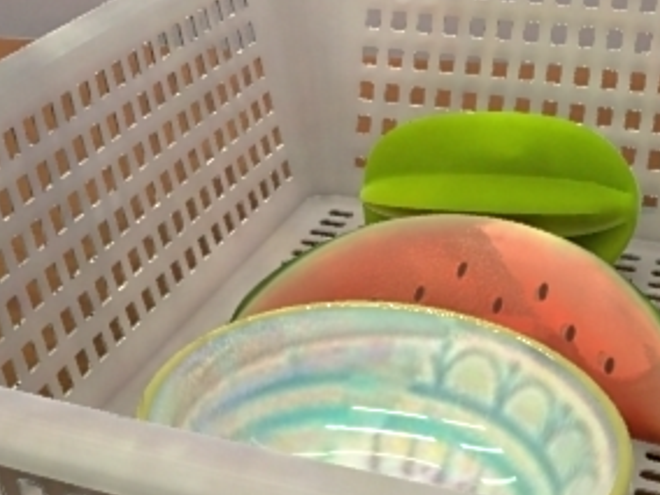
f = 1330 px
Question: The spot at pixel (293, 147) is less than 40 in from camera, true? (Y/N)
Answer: Y

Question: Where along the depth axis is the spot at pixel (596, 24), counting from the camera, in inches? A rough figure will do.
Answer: 20

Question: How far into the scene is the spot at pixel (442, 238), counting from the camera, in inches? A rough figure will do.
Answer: 17

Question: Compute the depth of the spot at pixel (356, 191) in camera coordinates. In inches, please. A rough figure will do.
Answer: 21

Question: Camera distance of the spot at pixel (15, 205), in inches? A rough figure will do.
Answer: 15

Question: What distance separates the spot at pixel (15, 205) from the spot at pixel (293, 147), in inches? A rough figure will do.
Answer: 7

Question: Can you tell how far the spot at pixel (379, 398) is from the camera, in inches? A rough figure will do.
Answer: 15

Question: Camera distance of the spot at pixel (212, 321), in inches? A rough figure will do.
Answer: 18

